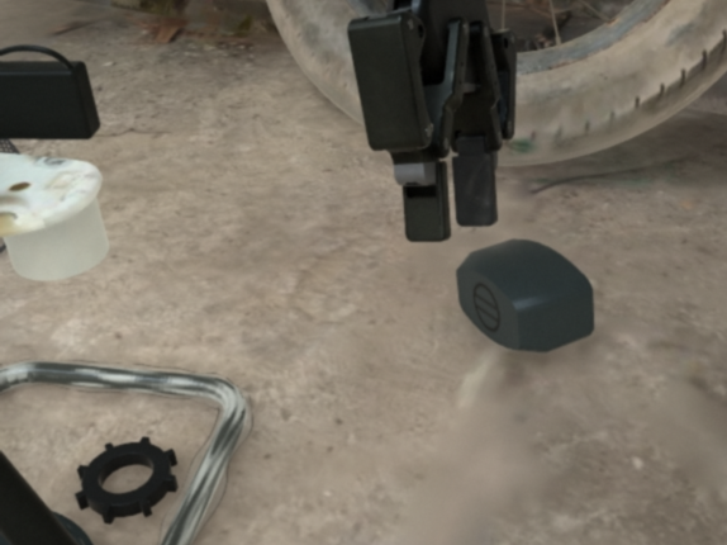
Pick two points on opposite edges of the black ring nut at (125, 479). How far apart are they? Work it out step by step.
Actual size ≈ 4.6 cm
Endpoints: (82, 489), (171, 470)
Size in the image = √((171 - 82)² + (489 - 470)²) = 91 px
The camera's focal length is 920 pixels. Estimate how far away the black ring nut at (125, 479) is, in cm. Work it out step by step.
Depth = focal length × actual size / size in the image = 920 × 4.6 / 91 = 46.5 cm
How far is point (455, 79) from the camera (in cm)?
42.4
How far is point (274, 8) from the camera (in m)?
0.791
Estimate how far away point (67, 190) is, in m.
0.274
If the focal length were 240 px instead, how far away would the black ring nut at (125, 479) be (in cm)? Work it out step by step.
Depth = focal length × actual size / size in the image = 240 × 4.6 / 91 = 12.1 cm
